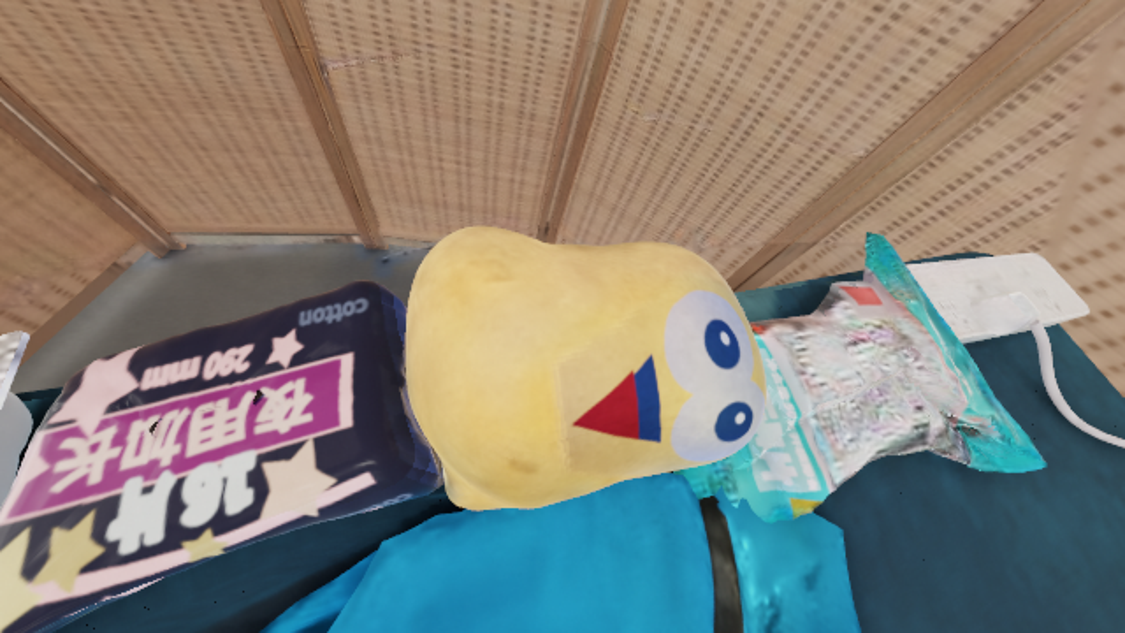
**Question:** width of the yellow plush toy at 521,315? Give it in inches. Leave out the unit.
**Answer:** 3.7

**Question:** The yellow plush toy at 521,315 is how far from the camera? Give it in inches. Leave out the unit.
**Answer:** 4.5

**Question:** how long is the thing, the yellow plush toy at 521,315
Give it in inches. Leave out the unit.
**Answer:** 5.3

